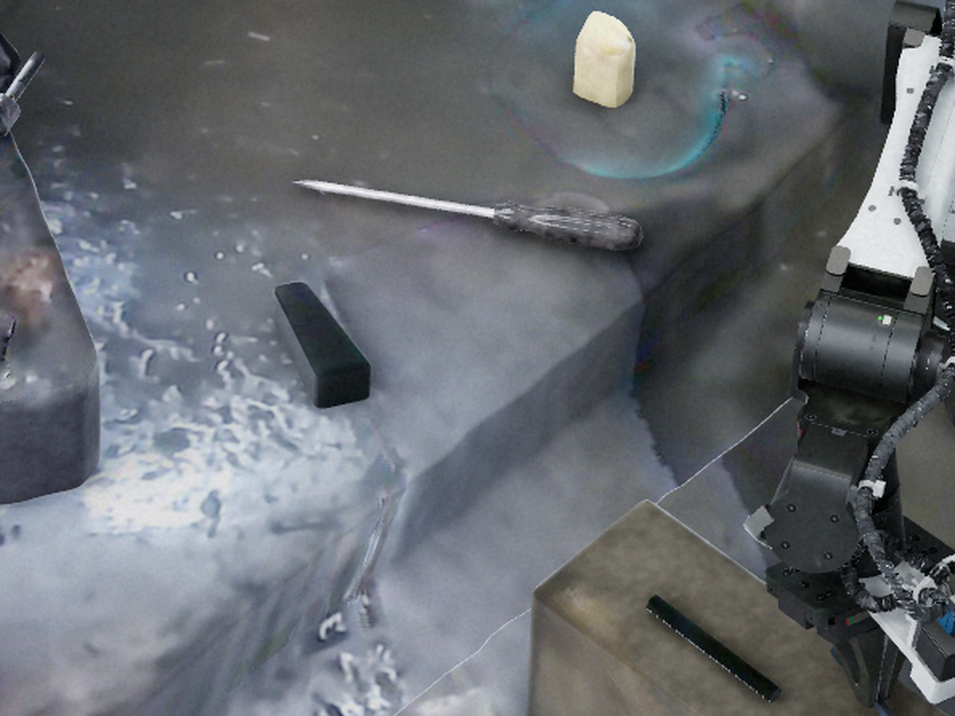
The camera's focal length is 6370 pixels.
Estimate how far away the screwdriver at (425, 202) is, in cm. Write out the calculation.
True span ~ 24.4 cm
Opposite edges: (292, 181), (643, 237)
Apparent span = sqrt((643 - 292)**2 + (237 - 181)**2) = 355 px
Distance from the camera = focal length * true span / apparent span = 6370 * 24.4 / 355 = 437.8 cm
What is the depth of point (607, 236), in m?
4.33
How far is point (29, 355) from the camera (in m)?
4.10
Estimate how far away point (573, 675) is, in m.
4.00
